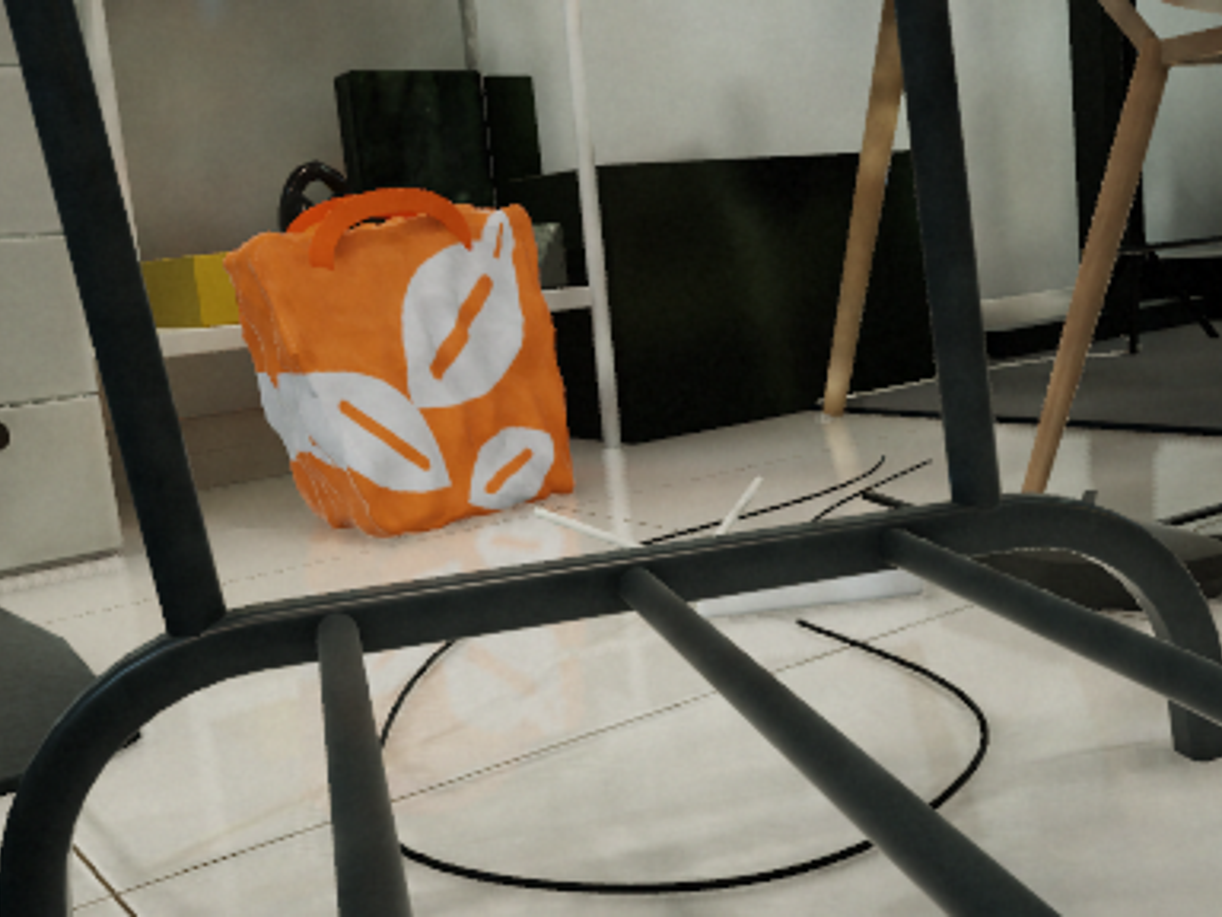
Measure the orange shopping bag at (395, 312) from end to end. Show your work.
Physical size ≈ 35.6 cm
Opposite edges: (363, 194), (452, 521)
Size in pixels = sqrt((452 - 363)^2 + (521 - 194)^2) = 339 px
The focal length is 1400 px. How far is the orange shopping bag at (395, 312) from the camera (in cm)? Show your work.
Distance from the camera = focal length * physical size / size in pixels = 1400 * 35.6 / 339 = 147.0 cm
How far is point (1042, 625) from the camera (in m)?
0.47
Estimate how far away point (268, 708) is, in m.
0.88
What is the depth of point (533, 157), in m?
2.04
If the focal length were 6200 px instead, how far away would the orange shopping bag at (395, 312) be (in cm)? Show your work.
Distance from the camera = focal length * physical size / size in pixels = 6200 * 35.6 / 339 = 651.1 cm
